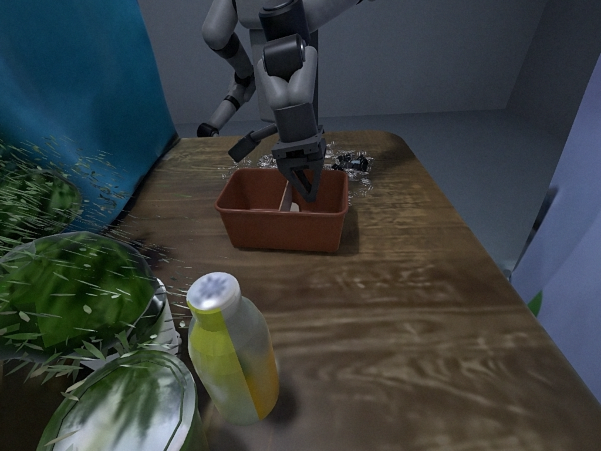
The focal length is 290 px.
Is the spot at (101, 295) nearer to the point the photo was taken from than the spot at (40, 157)? Yes or no?
Yes
Camera-to-bottle near (222, 368) range (cm)?
Roughly 22.2 centimeters
From where this photo was taken, how far away is the spot at (34, 245) (cm)?
Roughly 24.1 centimeters
Which is the far one, the green plant near (93, 311) or the spot at (83, 14)?
The spot at (83, 14)
Find the depth of the spot at (24, 145). Measure in cm.
Roughly 40.1 centimeters
From where this photo was taken, how far away is the spot at (519, 273) (cm)?
Roughly 116.6 centimeters
